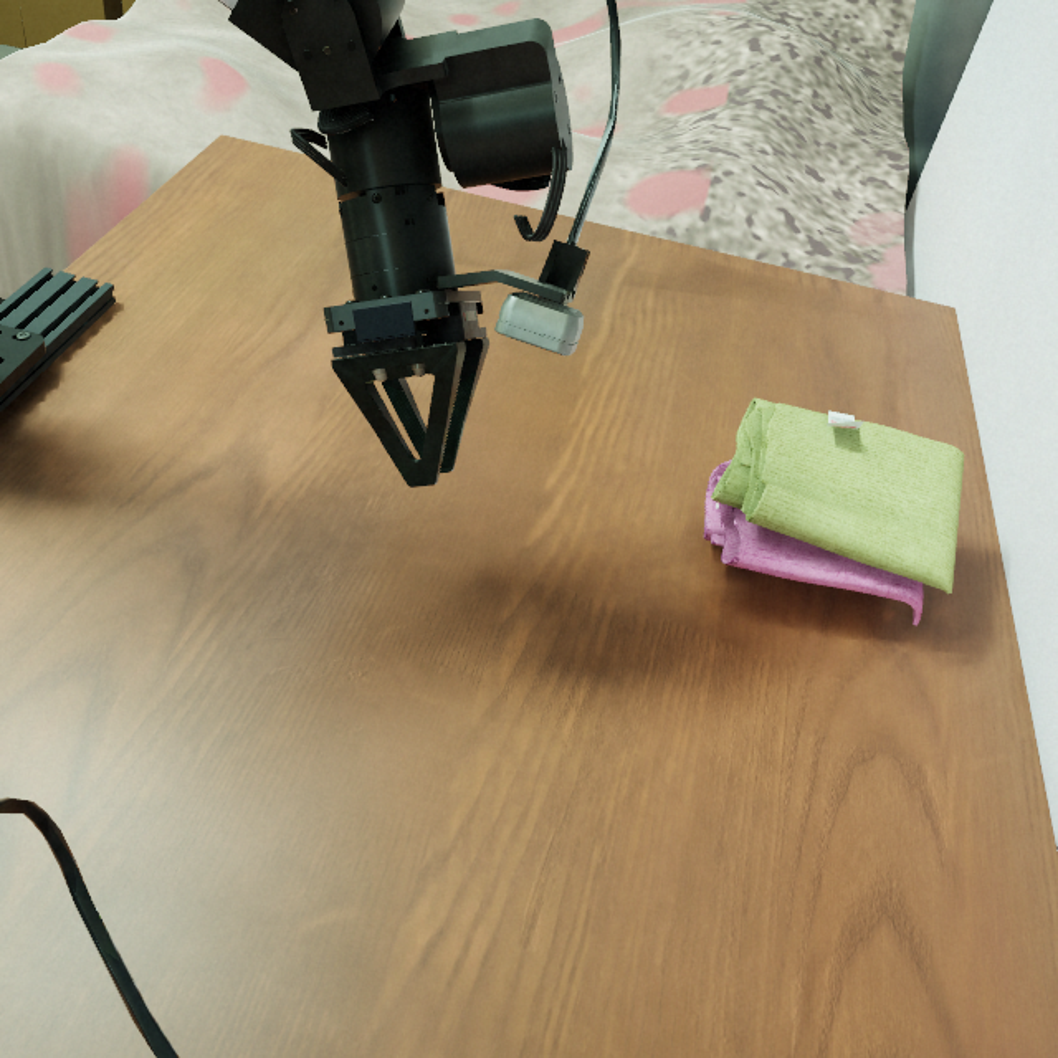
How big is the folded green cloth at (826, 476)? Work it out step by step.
Physical span: about 15.7 cm
Opposite edges: (736, 445), (958, 522)
Span in the image = sqrt((958 - 736)^2 + (522 - 445)^2) = 235 px
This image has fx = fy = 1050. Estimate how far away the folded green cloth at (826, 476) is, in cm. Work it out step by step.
Distance from the camera = focal length * physical span / span in the image = 1050 * 15.7 / 235 = 70.1 cm
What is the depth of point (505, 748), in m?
0.605
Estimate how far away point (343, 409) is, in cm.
81.3
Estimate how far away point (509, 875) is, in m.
0.548
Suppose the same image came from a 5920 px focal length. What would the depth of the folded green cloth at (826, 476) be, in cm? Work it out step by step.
Distance from the camera = focal length * physical span / span in the image = 5920 * 15.7 / 235 = 395.5 cm
